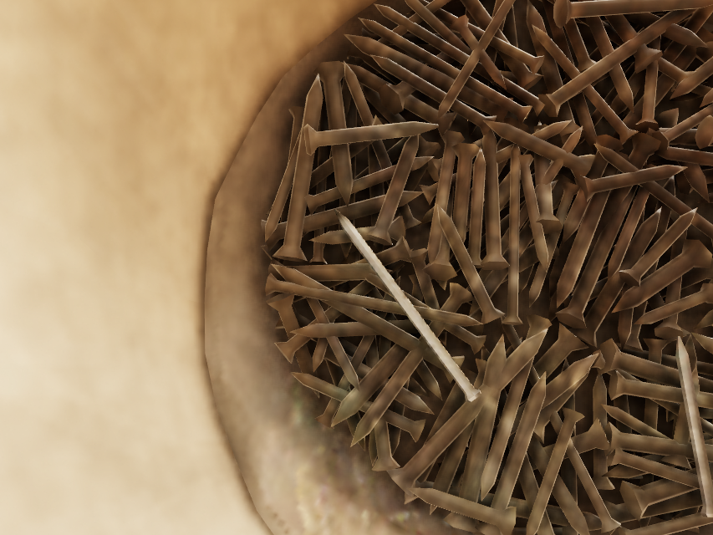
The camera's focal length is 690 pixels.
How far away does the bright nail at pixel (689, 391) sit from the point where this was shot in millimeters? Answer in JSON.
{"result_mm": 138}
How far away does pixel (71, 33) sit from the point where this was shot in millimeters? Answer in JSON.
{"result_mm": 112}
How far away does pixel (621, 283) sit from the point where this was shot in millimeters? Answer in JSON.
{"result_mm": 149}
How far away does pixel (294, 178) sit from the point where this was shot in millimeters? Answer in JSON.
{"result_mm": 153}
